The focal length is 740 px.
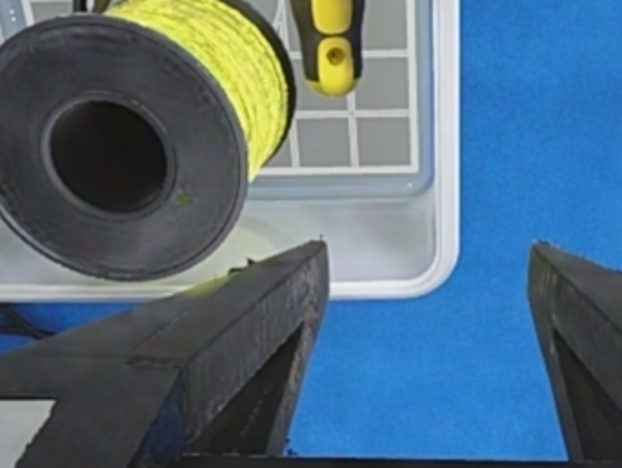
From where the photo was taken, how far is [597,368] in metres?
0.107

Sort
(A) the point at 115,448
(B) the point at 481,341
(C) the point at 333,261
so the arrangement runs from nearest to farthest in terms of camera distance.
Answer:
(A) the point at 115,448 < (C) the point at 333,261 < (B) the point at 481,341

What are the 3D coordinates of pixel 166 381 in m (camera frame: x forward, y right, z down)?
(0.089, -0.016, 0.017)

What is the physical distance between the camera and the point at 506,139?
0.948ft

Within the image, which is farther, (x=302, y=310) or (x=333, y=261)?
(x=333, y=261)

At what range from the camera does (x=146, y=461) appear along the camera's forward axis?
0.086 metres

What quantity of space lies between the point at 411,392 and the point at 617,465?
270 mm

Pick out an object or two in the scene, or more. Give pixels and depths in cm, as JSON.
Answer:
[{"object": "black cord", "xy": [6, 330], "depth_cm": 36.0}]

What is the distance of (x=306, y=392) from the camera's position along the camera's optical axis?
14.07 inches

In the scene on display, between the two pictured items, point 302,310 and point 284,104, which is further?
point 284,104

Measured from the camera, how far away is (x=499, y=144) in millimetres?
290

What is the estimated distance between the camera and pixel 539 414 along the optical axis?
0.344m

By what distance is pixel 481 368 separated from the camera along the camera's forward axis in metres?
0.338

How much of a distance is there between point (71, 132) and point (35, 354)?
15.1 cm

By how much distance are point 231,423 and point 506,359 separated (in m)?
0.227

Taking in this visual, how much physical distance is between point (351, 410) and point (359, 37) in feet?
0.600

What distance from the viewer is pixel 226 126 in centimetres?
21.1

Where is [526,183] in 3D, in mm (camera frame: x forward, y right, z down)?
(296, 89, -21)
